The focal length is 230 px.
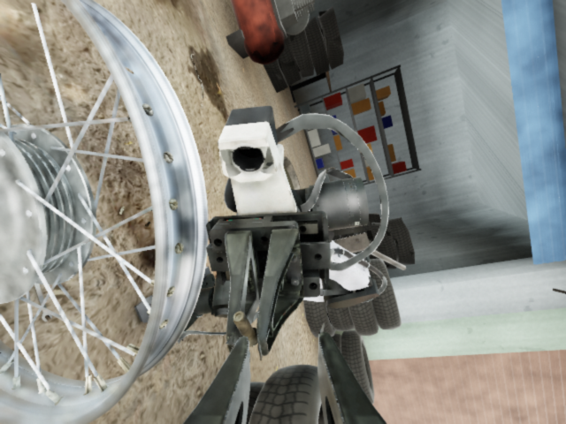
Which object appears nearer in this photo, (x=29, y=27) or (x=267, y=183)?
(x=267, y=183)

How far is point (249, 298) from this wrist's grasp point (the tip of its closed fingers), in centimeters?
8.8

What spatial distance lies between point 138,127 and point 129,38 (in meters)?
0.120

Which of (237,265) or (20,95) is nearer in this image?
(237,265)

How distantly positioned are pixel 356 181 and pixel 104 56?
0.236m

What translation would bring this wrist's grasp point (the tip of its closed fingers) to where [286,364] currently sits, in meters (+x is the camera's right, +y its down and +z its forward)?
(0.024, 0.872, 1.327)

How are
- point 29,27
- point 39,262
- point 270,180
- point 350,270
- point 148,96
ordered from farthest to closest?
point 29,27 → point 350,270 → point 39,262 → point 148,96 → point 270,180

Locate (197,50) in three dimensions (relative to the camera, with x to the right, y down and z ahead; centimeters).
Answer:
(-47.3, -89.5, 129.8)

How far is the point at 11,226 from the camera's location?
0.220m

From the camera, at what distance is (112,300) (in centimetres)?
58.0

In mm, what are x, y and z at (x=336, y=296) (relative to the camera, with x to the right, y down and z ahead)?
(115, 182, 503)

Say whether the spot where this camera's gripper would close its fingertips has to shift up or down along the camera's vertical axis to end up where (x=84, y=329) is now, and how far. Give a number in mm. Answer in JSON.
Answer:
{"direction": "down", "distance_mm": 66}

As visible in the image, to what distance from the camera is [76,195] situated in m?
0.261

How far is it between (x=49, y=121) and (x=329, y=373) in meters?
0.777

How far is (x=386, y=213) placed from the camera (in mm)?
232

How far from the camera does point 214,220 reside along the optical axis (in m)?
0.200

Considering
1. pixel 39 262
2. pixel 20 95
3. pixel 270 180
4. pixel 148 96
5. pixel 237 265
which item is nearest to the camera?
pixel 237 265

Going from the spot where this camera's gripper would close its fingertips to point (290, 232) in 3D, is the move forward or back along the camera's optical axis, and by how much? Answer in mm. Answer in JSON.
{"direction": "forward", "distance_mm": 71}

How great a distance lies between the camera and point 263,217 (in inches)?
7.49

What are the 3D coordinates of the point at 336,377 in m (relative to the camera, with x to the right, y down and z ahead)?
(0.015, 0.048, 0.067)

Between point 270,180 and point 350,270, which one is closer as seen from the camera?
point 270,180

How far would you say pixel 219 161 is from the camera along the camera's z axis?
49.92 inches

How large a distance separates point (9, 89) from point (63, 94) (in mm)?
111

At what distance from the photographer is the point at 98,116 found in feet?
2.188

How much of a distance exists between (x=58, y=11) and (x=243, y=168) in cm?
89.8

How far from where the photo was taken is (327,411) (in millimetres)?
76

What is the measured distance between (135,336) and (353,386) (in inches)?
28.83
